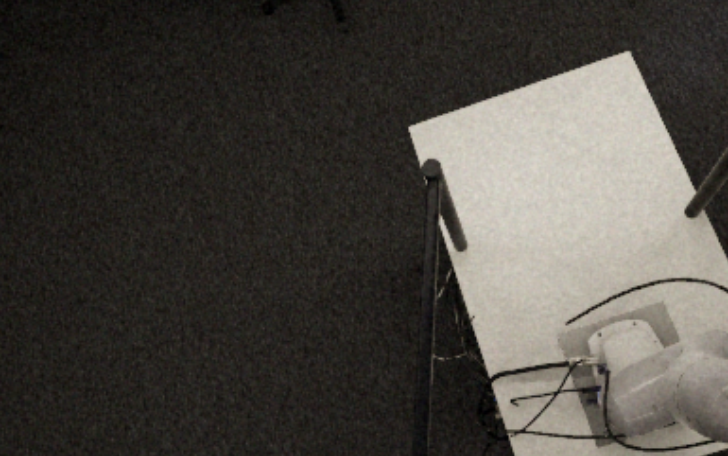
Of the spot at pixel <333, 443> and the spot at pixel <607, 328>, the one sitting further away is the spot at pixel <333, 443>.
From the camera, the spot at pixel <432, 434> is more distant than the spot at pixel <430, 350> by 1.15 meters.
In camera coordinates, the spot at pixel <433, 197> has a depth of 1.11 meters.
The actual distance between the spot at pixel <647, 388> and the spot at pixel <430, 350> is close to 0.35 meters.
The spot at pixel <581, 347> appears at a camera distance of 1.42 meters.
From the look of it, the spot at pixel <647, 388> is 1.00 meters from the camera.
